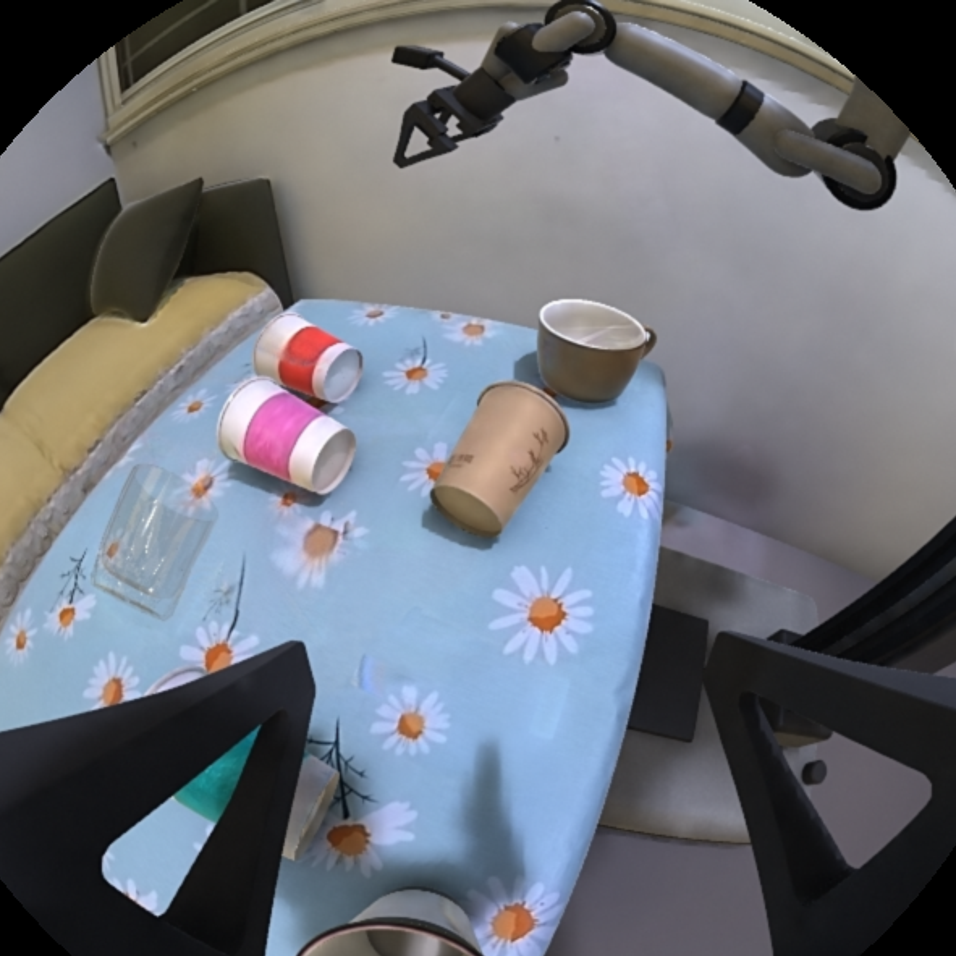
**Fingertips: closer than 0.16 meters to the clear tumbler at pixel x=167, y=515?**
No

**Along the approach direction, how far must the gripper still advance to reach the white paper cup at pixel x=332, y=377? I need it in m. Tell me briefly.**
Still 0.299 meters.

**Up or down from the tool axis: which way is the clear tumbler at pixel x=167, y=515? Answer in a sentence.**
For pointing at the clear tumbler at pixel x=167, y=515, the required vertical shift in the tool frame is down.

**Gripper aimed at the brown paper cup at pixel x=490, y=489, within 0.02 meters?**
Yes

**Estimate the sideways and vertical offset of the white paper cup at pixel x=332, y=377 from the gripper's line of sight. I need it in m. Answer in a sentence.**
Translate 0.132 meters to the left and 0.062 meters up.

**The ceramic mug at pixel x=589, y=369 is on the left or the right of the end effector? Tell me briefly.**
right

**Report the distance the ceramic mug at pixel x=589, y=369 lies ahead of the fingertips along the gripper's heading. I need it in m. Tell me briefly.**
Approx. 0.283 meters.

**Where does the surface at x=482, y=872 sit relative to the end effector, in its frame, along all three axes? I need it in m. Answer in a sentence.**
It needs 0.002 meters to the left, 0.172 meters down and 0.022 meters forward.

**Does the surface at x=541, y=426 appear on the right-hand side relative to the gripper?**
Yes

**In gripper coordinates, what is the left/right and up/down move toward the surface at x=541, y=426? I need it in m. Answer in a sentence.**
The alignment correction needed for the surface at x=541, y=426 in the end effector's frame is 0.038 meters to the right and 0.026 meters up.

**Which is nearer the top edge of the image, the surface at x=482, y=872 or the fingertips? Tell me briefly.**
The fingertips are closer to the top edge than the surface at x=482, y=872.

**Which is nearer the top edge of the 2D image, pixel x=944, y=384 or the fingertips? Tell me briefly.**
Pixel x=944, y=384 is nearer the top of the 2D image than the fingertips.

